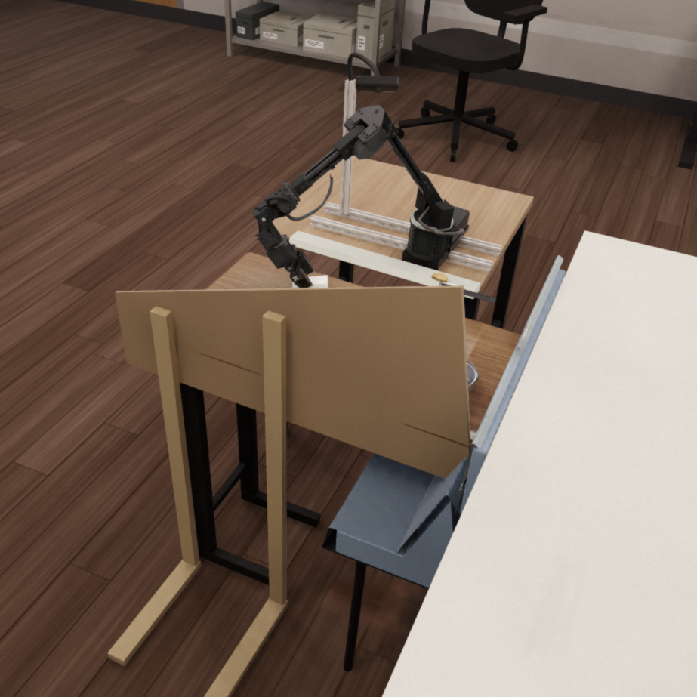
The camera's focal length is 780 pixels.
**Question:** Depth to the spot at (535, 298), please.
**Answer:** Approximately 2.92 m

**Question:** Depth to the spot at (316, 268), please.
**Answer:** Approximately 3.02 m

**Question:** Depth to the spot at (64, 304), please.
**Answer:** Approximately 2.75 m

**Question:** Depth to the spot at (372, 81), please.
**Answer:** Approximately 1.58 m

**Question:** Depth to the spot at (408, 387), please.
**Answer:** Approximately 1.29 m

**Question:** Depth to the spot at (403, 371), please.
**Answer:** Approximately 1.28 m

